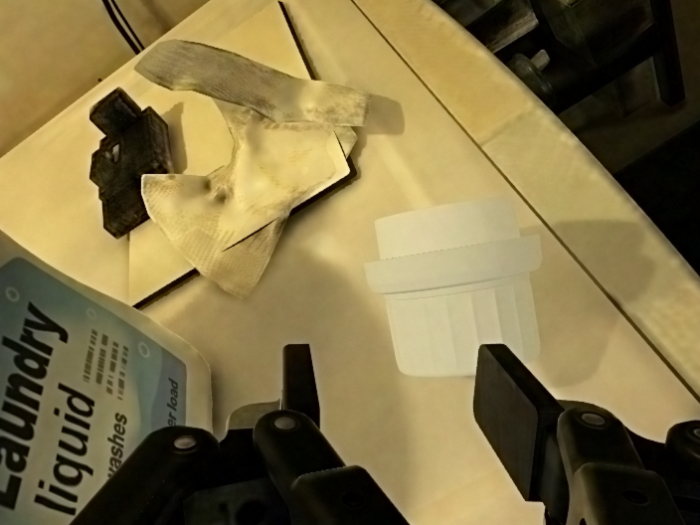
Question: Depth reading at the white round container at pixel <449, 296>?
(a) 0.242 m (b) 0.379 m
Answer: a

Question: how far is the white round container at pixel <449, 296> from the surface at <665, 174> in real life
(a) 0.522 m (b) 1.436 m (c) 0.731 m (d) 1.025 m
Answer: b

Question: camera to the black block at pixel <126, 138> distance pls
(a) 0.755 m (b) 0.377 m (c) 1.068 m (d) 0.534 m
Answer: d

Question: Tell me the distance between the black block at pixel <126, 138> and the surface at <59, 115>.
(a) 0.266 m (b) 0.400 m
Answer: a

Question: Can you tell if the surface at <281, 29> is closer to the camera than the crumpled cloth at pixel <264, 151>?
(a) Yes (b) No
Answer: b

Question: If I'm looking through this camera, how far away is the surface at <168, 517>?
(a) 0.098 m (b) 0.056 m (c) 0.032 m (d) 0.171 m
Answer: a

